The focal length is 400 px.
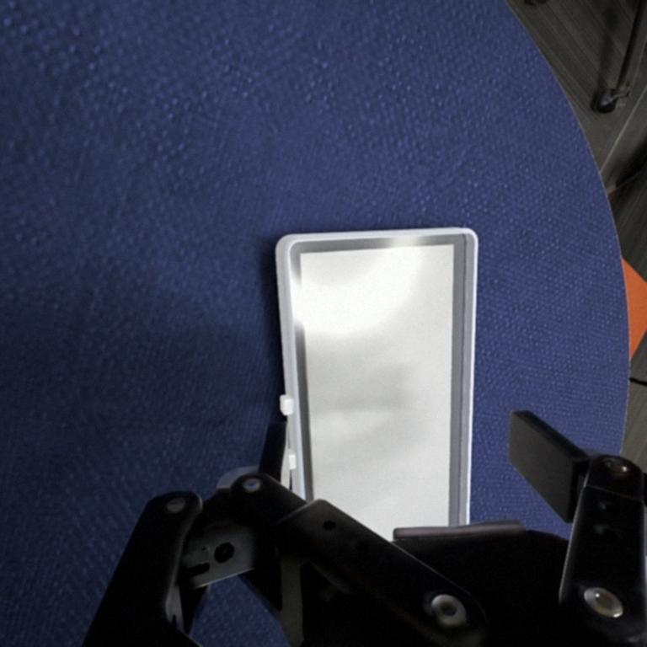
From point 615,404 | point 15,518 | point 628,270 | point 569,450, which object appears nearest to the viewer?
point 569,450

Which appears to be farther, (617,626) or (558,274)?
(558,274)

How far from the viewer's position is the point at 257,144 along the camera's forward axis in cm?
16.7

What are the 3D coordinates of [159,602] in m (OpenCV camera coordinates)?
(-0.029, 0.050, 0.071)

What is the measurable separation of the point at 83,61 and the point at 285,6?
0.08 m

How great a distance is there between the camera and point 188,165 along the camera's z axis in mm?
159

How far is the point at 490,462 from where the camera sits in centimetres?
24.8

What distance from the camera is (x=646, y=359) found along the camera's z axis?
149.3 cm

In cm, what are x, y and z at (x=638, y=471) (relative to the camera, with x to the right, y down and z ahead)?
(8.4, 3.9, 10.5)

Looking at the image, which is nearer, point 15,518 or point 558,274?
point 15,518

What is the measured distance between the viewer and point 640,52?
1.08m

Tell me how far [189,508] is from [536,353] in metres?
0.22

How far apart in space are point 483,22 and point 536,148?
0.224ft

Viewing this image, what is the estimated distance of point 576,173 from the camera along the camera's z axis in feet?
0.76

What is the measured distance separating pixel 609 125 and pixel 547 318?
1.37 meters

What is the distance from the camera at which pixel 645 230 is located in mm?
1367

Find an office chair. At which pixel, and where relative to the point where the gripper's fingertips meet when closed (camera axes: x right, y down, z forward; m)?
(634,52), offset (0.816, -0.778, 0.910)

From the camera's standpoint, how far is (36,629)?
0.17 m
